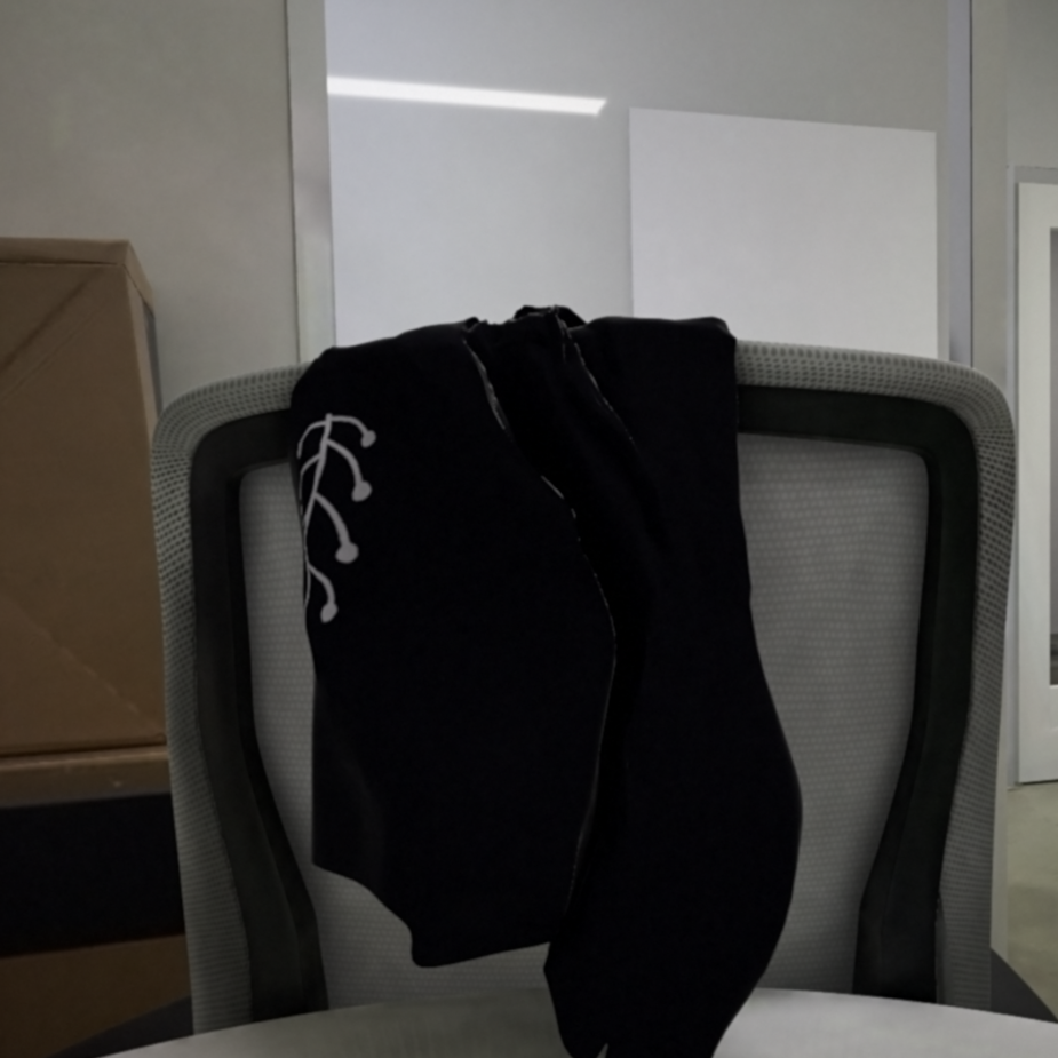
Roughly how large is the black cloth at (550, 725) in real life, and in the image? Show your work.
Actual span ≈ 30.6 cm
Endpoints: (526, 305), (570, 1055)
Span in pixels = √((570 − 526)² + (1055 − 305)²) = 751 px
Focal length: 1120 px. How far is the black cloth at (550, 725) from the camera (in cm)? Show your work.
Depth = focal length × actual span / span in pixels = 1120 × 30.6 / 751 = 45.6 cm
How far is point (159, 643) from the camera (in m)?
1.212
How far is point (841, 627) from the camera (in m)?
0.566
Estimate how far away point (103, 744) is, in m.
1.188
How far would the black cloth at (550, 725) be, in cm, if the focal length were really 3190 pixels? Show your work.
Depth = focal length × actual span / span in pixels = 3190 × 30.6 / 751 = 130.0 cm
